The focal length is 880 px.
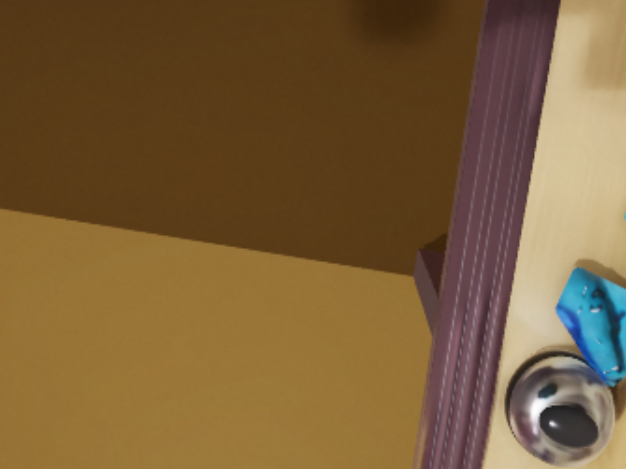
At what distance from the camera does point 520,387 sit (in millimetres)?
568

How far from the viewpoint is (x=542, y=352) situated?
578 millimetres

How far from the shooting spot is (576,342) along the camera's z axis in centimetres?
56.8

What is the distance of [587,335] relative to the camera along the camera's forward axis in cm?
55.9

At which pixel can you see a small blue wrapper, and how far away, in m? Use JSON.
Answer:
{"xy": [597, 331], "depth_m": 0.556}

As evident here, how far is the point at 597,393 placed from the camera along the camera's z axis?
22.04 inches

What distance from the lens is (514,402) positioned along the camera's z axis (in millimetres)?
570

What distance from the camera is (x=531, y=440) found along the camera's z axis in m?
0.567

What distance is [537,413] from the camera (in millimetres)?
561
